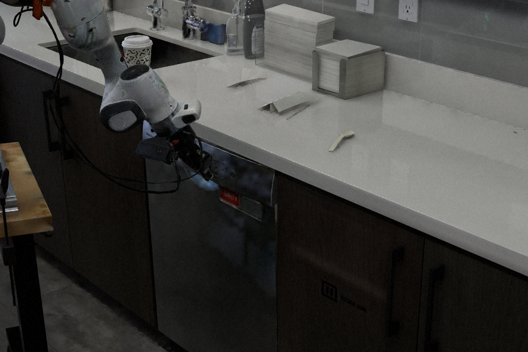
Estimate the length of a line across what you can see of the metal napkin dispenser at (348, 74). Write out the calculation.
Real size: about 11.5 cm
Edges: (348, 59), (349, 99)
Apparent size = sqrt((349 - 348)^2 + (99 - 59)^2) = 40 px
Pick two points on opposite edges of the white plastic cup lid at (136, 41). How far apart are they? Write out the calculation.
Real size: about 8.8 cm
Edges: (122, 41), (152, 41)
Apparent size = 152 - 122 = 30 px
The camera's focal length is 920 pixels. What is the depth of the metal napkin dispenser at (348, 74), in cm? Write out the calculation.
Depth = focal length * real size / apparent size = 920 * 11.5 / 40 = 264.5 cm
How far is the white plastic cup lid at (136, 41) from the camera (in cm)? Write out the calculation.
Depth = focal length * real size / apparent size = 920 * 8.8 / 30 = 269.9 cm
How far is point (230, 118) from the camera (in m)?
2.431
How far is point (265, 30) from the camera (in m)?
2.871
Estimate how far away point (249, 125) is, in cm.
237.8
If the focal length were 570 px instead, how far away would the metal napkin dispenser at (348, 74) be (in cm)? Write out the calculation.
Depth = focal length * real size / apparent size = 570 * 11.5 / 40 = 163.9 cm
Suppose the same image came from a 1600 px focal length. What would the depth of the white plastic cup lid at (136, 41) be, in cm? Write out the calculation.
Depth = focal length * real size / apparent size = 1600 * 8.8 / 30 = 469.3 cm
